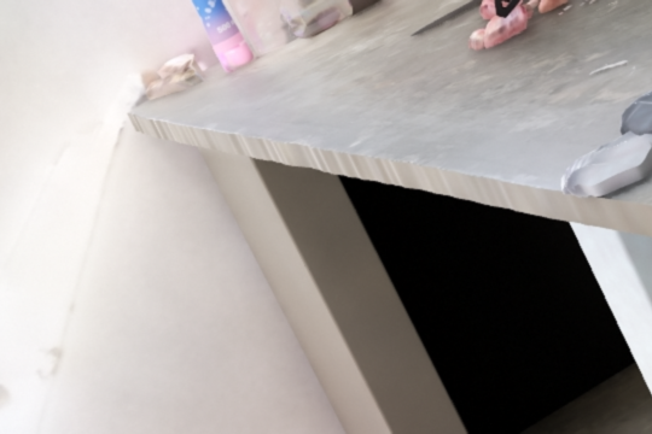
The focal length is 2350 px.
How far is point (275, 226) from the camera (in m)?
4.218
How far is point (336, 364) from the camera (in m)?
4.362
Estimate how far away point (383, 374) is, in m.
4.239
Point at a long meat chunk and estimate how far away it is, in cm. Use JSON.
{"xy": [500, 24], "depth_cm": 338.5}
